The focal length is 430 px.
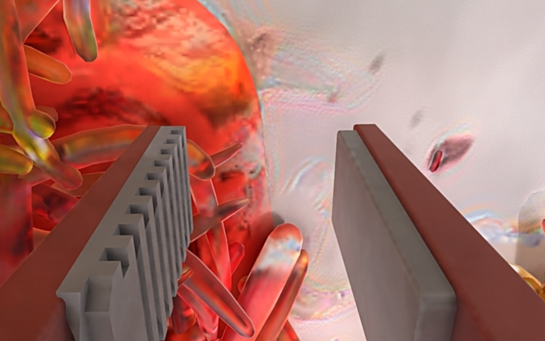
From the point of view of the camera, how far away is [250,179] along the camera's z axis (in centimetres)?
14.9

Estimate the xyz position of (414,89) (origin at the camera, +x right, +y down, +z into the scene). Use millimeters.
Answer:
(50, -29, 150)

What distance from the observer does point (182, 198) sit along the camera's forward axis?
69 mm

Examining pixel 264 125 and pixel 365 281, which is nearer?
pixel 365 281

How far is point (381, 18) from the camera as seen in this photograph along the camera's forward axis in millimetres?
146

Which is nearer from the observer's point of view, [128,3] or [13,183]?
[13,183]

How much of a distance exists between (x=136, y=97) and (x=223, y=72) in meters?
0.029

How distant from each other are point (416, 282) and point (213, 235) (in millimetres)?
108

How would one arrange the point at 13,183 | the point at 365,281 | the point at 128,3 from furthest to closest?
the point at 128,3 > the point at 13,183 > the point at 365,281

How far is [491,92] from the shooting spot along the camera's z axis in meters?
0.152

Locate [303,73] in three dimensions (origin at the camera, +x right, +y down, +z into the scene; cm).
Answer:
(1.1, -3.4, 14.7)

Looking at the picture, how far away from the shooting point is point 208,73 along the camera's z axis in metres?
0.135

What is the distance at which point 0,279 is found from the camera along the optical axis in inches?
4.13

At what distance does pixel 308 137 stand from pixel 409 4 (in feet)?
0.189

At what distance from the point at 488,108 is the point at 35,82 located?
0.148 meters

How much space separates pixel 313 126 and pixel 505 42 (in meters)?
0.074

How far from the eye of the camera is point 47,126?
10.0 cm

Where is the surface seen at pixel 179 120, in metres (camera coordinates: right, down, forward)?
(-0.029, -0.015, 0.129)

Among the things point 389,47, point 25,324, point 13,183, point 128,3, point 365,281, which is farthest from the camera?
point 389,47

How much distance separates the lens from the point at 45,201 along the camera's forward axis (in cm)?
11.1

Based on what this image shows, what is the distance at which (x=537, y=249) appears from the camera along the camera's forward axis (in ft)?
0.529

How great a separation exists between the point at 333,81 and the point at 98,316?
0.126m
